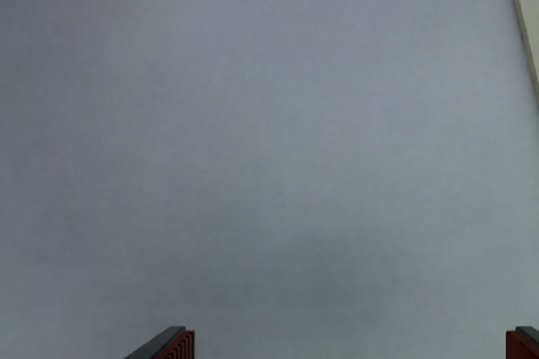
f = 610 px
**How far must you still advance to be level with point [424, 232]? Report lengths in inches. Just the number.**
4.8

**Side of point [424, 232] with respect to the end effector: left or right?**
right

**Sideways and up-down adjustment to point the claw at point [70, 154]? Report lengths in inches.**
left by 5.4 / up by 2.6

**From what the wrist cam shows, up or down to be dead-on point [424, 232]?**
up

